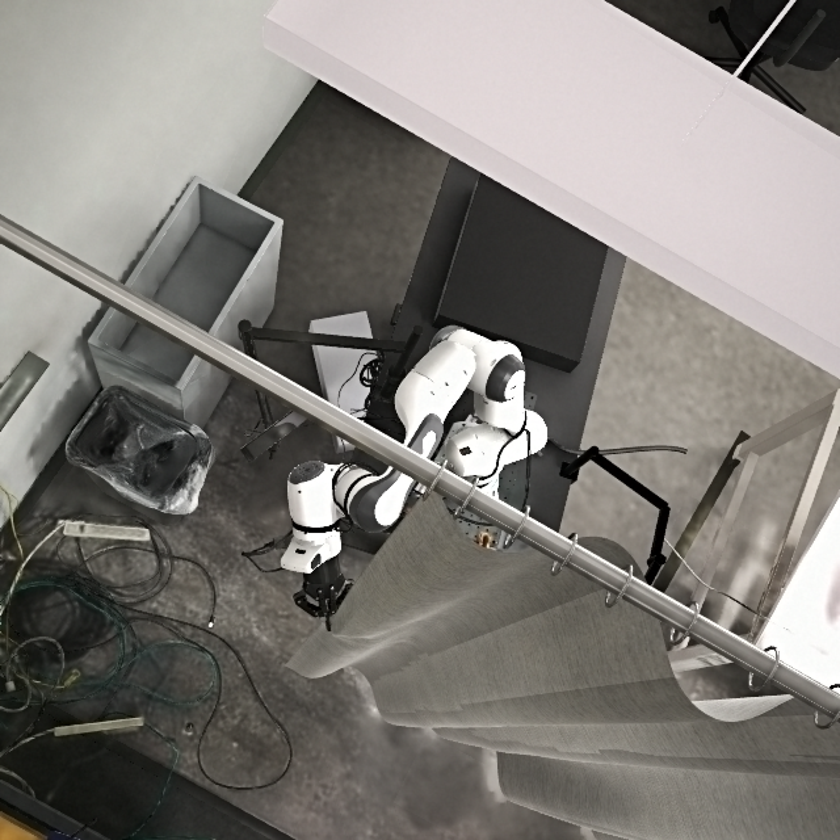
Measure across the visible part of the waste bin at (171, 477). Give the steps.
Physical size ≈ 39.9 cm
Edges: (80, 421), (201, 487)
Size in pixels = sqrt((201 - 80)^2 + (487 - 421)^2) = 138 px
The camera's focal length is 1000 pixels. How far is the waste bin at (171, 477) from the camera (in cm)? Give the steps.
Distance = focal length * physical size / size in pixels = 1000 * 39.9 / 138 = 289.1 cm
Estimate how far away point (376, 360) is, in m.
2.92
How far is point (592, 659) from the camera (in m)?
1.25
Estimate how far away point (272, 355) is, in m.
3.62
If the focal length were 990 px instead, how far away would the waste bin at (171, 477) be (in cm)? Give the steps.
Distance = focal length * physical size / size in pixels = 990 * 39.9 / 138 = 286.2 cm
